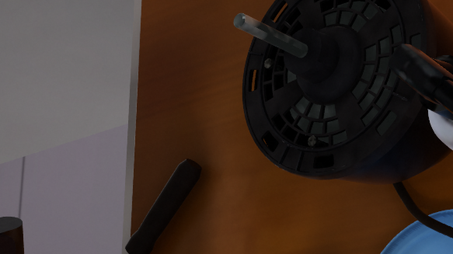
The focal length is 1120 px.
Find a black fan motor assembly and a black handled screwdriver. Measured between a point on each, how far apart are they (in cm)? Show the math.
Black fan motor assembly: pixel (333, 20), depth ≈ 63.8 cm
Black handled screwdriver: pixel (159, 221), depth ≈ 79.5 cm
Offset across the image ≈ 16.7 cm
Depth offset = 79.5 - 63.8 = 15.7 cm
Straight-line distance = sqrt(offset across the image^2 + depth offset^2) = sqrt(16.7^2 + 15.7^2) = 22.9 cm
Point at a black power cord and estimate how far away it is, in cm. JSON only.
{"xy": [429, 220], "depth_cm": 63.5}
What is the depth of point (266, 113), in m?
0.645
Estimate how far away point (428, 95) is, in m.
0.462
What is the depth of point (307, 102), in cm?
63.5
